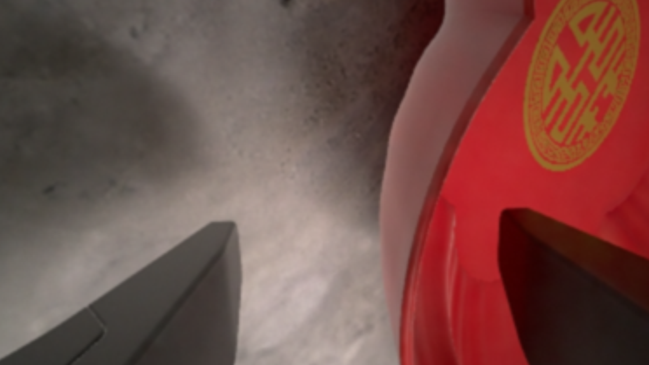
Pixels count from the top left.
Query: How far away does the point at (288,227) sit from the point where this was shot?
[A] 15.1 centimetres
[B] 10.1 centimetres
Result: [A] 15.1 centimetres
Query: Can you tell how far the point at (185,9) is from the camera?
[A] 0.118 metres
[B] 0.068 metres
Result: [A] 0.118 metres
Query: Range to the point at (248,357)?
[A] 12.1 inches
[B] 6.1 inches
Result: [B] 6.1 inches
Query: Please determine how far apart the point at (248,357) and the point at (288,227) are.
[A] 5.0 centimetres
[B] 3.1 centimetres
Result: [B] 3.1 centimetres
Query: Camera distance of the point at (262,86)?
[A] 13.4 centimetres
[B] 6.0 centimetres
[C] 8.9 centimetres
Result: [A] 13.4 centimetres
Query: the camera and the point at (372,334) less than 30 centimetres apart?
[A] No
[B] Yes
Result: [B] Yes
